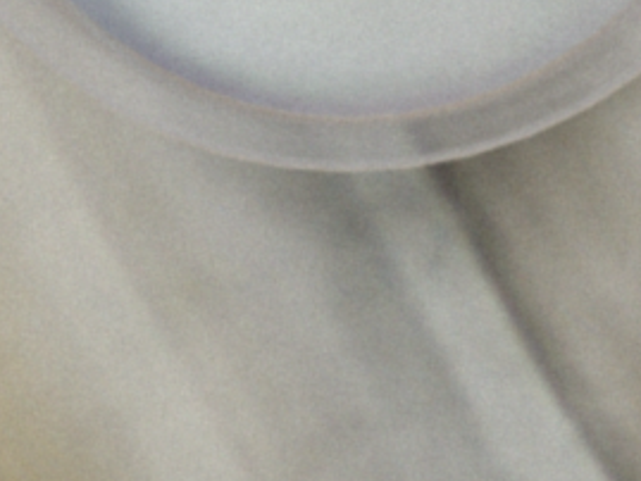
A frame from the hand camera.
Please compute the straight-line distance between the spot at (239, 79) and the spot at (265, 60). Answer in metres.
~0.003 metres.
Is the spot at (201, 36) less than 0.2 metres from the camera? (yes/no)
Yes.
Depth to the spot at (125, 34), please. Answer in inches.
~4.6 inches.
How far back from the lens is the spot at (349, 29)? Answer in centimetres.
~11.6 centimetres.
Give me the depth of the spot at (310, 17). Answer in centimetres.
~11.7 centimetres.
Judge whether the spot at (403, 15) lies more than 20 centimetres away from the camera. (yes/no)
No.
